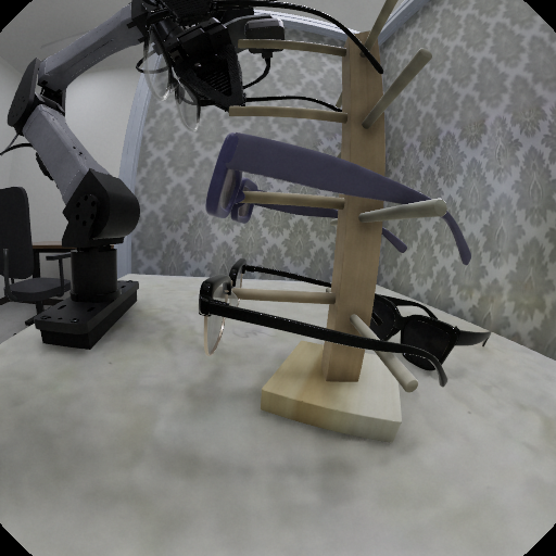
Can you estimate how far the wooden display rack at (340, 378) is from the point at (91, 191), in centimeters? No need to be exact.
Approx. 30 cm

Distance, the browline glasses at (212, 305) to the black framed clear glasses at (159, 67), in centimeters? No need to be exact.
Approx. 16 cm

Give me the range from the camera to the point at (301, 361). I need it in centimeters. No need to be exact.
Approx. 19 cm

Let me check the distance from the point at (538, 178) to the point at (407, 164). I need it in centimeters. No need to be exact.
Approx. 38 cm

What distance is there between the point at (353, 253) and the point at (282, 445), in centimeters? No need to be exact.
Approx. 12 cm

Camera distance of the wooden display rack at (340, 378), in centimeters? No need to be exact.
Approx. 17 cm

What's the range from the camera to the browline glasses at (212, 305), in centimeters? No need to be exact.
Approx. 10 cm

